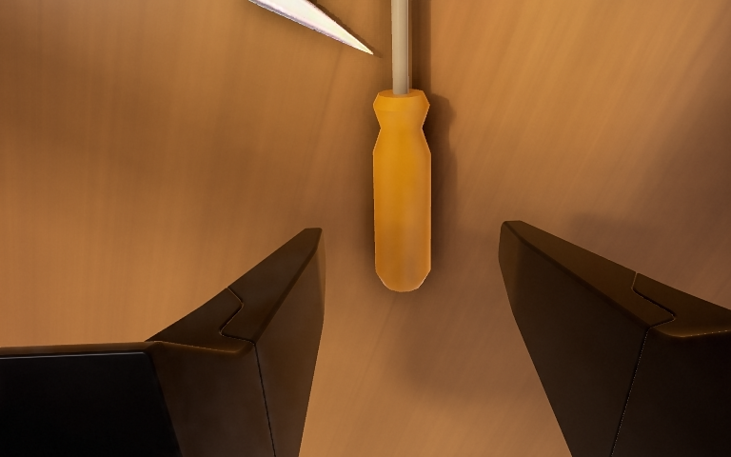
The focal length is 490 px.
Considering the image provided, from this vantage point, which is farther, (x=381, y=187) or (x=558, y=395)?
(x=381, y=187)

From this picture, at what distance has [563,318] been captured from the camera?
0.08 m

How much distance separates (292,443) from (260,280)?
2.8 cm

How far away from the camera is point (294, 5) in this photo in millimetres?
120

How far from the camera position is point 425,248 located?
0.464 ft

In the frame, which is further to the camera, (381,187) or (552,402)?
(381,187)

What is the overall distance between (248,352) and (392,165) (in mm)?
77

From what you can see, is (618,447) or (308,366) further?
(308,366)

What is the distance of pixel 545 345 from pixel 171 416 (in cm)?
7.0

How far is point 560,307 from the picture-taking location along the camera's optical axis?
8.4 cm

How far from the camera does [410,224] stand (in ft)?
0.44

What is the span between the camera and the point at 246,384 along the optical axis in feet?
0.20

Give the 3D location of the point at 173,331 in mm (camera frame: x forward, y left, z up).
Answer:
(66, 26, -14)

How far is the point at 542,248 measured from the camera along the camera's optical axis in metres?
0.09

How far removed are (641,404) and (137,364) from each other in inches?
2.43

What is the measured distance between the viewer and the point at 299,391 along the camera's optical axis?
3.40 inches

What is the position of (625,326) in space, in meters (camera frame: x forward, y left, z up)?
(0.067, -0.035, -0.013)
